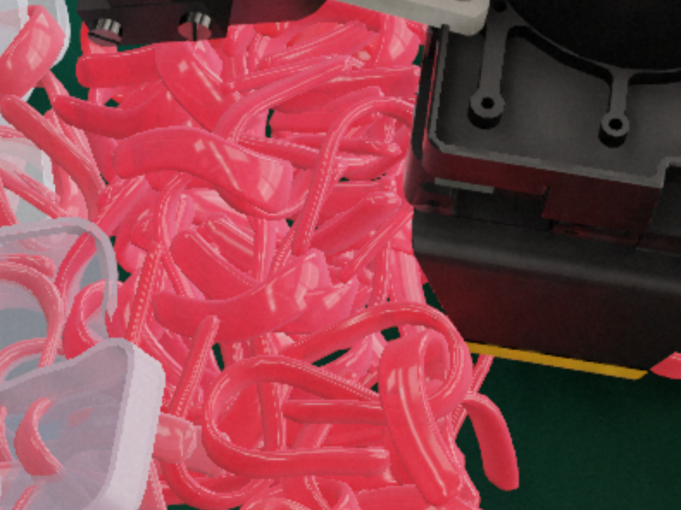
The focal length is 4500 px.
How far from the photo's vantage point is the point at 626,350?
83.3 centimetres

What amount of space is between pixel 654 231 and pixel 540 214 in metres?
0.022

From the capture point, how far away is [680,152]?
30.95 inches

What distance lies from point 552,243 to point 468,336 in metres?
0.035

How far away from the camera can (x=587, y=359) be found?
838 millimetres

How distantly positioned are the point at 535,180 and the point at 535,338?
0.197 ft

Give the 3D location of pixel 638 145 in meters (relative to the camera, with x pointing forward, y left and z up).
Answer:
(0.786, -0.052, 0.019)

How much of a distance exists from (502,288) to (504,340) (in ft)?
0.070

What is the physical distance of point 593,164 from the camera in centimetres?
78.3

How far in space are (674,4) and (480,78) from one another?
3.8cm

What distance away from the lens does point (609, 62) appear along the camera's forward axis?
0.788 meters

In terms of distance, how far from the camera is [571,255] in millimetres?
810

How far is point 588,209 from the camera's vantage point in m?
0.788

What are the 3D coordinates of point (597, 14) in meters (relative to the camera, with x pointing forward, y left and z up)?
(0.776, -0.044, 0.041)

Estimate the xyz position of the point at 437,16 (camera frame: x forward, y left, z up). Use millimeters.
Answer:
(788, -17, 42)

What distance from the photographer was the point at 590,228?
31.63 inches

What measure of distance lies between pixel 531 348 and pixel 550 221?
0.120ft

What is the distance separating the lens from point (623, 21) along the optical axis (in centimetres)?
77.6
